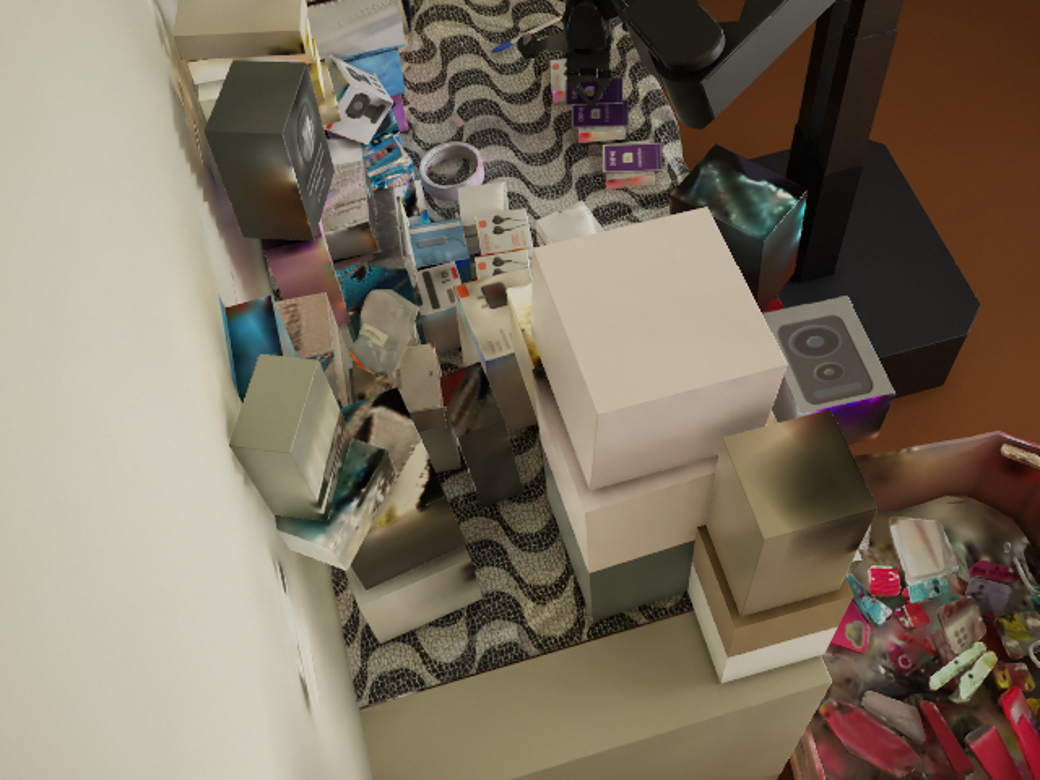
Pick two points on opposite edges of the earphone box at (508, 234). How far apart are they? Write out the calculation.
Actual span: about 7.3 cm
Edges: (479, 240), (529, 231)
Apparent span = sqrt((529 - 479)^2 + (240 - 231)^2) = 51 px
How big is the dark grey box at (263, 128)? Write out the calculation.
Actual span: about 21.0 cm
Edges: (246, 60), (292, 240)
Apparent span = sqrt((292 - 246)^2 + (240 - 60)^2) = 186 px
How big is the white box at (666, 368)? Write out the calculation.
Actual span: about 24.6 cm
Edges: (614, 229), (700, 459)
Apparent span = sqrt((700 - 614)^2 + (459 - 229)^2) = 246 px
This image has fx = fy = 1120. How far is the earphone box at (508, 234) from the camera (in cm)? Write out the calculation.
Depth = focal length * actual span / apparent span = 1120 * 7.3 / 51 = 160.3 cm
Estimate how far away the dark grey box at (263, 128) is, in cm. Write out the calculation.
Depth = focal length * actual span / apparent span = 1120 * 21.0 / 186 = 126.5 cm
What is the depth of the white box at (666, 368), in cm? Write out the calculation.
Depth = focal length * actual span / apparent span = 1120 * 24.6 / 246 = 112.0 cm
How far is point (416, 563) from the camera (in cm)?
129.7
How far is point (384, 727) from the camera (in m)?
1.35
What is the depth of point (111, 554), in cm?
60.9
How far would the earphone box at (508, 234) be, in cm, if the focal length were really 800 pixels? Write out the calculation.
Depth = focal length * actual span / apparent span = 800 * 7.3 / 51 = 114.5 cm
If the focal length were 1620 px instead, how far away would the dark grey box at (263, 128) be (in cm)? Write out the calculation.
Depth = focal length * actual span / apparent span = 1620 * 21.0 / 186 = 182.9 cm
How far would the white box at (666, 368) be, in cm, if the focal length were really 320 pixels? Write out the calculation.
Depth = focal length * actual span / apparent span = 320 * 24.6 / 246 = 32.0 cm
